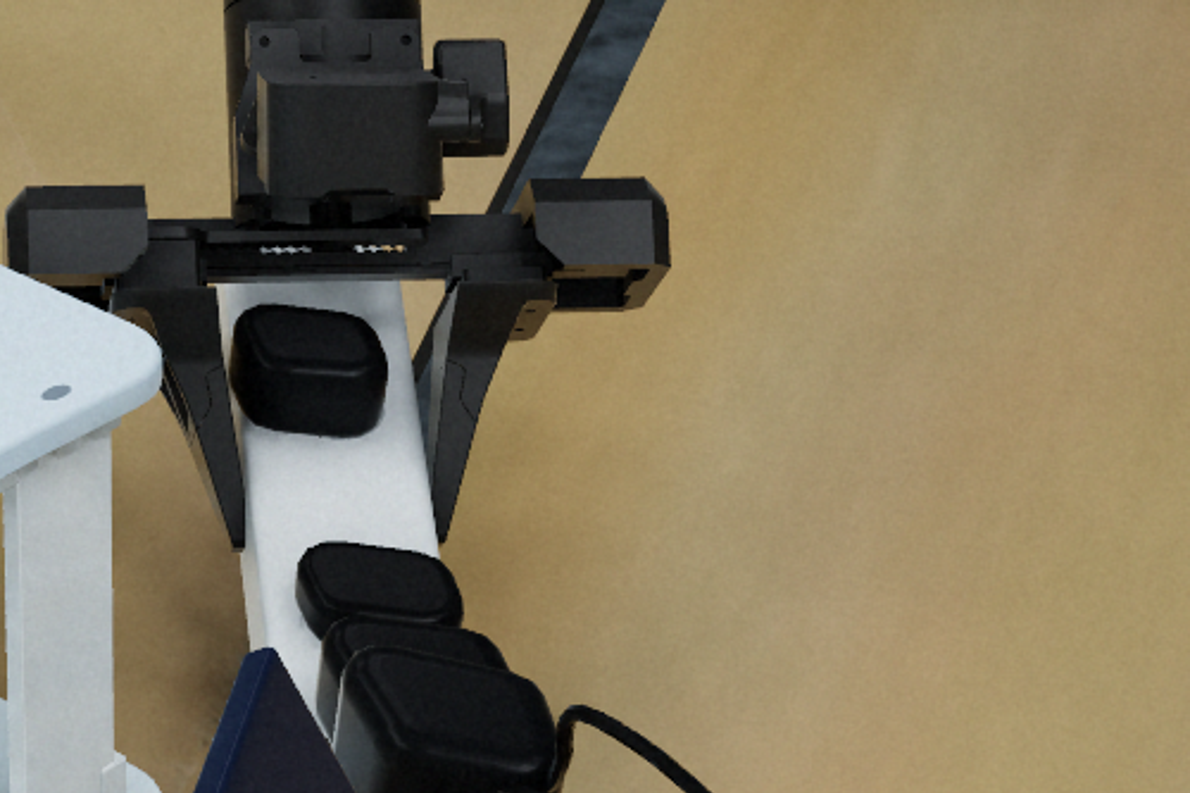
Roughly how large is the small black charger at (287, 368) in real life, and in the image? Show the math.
Actual span: about 4.7 cm
Opposite edges: (228, 362), (387, 380)
Span in pixels = sqrt((387 - 228)^2 + (380 - 362)^2) = 160 px
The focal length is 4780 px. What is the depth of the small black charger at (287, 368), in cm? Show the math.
Distance = focal length * actual span / span in pixels = 4780 * 4.7 / 160 = 140.4 cm
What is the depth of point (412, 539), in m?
1.331
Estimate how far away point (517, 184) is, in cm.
166.4
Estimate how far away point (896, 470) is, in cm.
150.7
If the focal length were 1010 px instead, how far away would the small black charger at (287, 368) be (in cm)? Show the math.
Distance = focal length * actual span / span in pixels = 1010 * 4.7 / 160 = 29.7 cm
